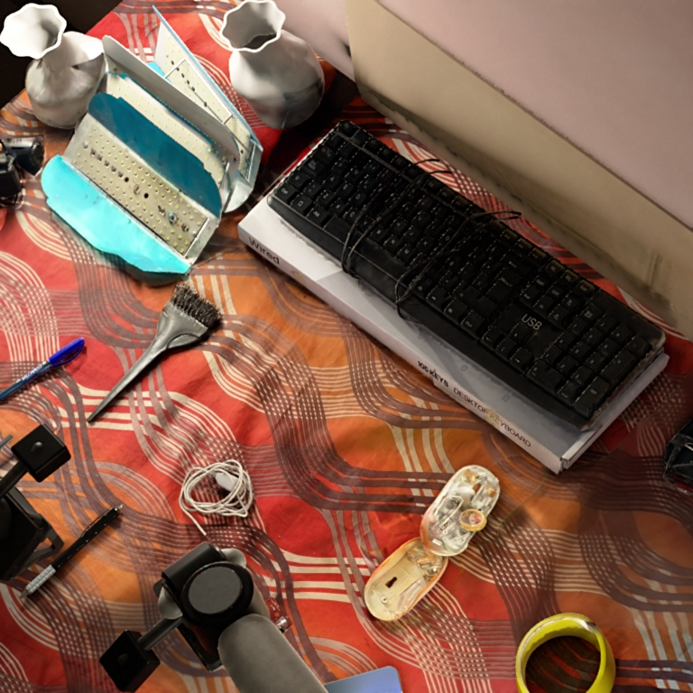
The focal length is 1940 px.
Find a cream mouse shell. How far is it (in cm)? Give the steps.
Position in the image: (423, 572)
Edges: (385, 560), (422, 597)
Span in pixels = √((422 - 385)² + (597 - 560)²) = 52 px
Physical span ≈ 5.3 cm
Distance from the camera = focal length × physical span / span in pixels = 1940 × 5.3 / 52 = 197.7 cm
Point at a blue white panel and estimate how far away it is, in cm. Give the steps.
Position in the image: (153, 227)
Edges: (92, 244), (174, 140)
Span in pixels = √((174 - 92)² + (244 - 140)²) = 132 px
Physical span ≈ 15.0 cm
Distance from the camera = focal length × physical span / span in pixels = 1940 × 15.0 / 132 = 220.5 cm
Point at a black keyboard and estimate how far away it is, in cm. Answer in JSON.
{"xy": [461, 254], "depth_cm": 202.7}
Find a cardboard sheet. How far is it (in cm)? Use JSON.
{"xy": [463, 103], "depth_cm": 203.3}
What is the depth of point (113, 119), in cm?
222.1
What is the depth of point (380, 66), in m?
2.121
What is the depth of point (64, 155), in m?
2.262
